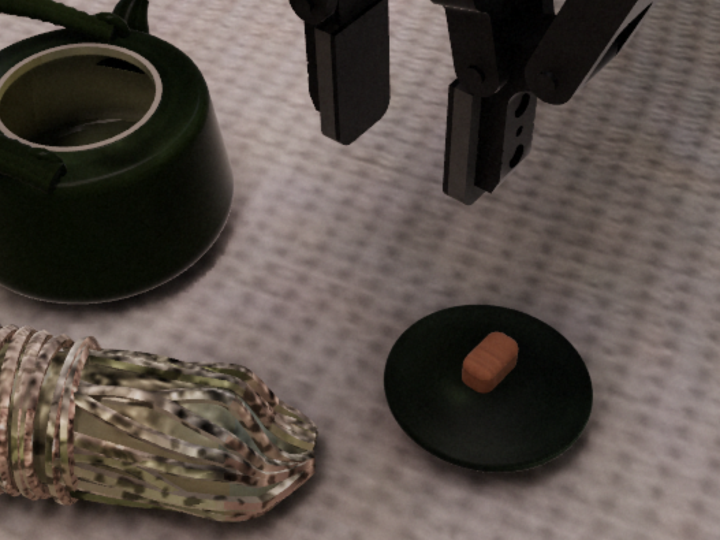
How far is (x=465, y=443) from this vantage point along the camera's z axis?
1.175 feet

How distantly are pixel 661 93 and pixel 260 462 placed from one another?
0.789 feet

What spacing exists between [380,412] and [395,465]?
0.02 metres

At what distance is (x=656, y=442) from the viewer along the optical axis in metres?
0.38

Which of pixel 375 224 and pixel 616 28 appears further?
pixel 375 224

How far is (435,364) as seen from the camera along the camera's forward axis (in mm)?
374

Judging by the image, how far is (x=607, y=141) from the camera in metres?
0.47

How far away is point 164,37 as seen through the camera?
0.51m

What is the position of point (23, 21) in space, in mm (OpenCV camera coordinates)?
(-145, -107, 521)

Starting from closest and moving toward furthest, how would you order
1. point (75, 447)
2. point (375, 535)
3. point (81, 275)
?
point (75, 447) → point (375, 535) → point (81, 275)

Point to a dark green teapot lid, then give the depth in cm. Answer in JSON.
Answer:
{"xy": [541, 402], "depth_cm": 36.6}

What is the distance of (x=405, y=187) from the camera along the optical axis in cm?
45.3

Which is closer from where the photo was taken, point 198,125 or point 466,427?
point 466,427

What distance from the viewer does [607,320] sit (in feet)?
1.35

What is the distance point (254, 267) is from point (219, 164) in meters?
0.04

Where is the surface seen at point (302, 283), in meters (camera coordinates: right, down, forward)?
(-0.019, 0.005, 0.420)

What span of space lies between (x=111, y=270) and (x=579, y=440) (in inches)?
6.02

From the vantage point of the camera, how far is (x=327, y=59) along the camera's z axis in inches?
12.32
